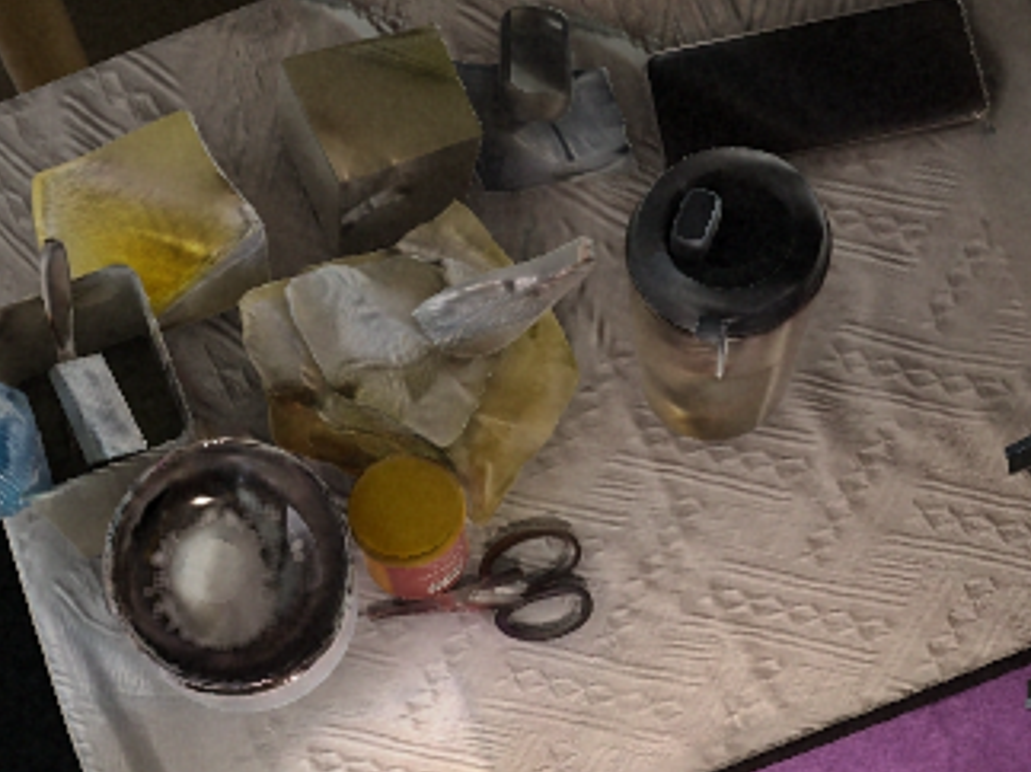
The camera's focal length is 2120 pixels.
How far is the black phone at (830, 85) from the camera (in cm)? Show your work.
Real size ≈ 16.9 cm
Endpoints: (651, 121), (976, 56)
Size in the image = √((976 - 651)² + (121 - 56)²) = 331 px
Depth = focal length × real size / size in the image = 2120 × 16.9 / 331 = 108.2 cm
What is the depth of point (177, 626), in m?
1.042
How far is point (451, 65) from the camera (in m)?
1.088
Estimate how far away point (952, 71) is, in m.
1.107
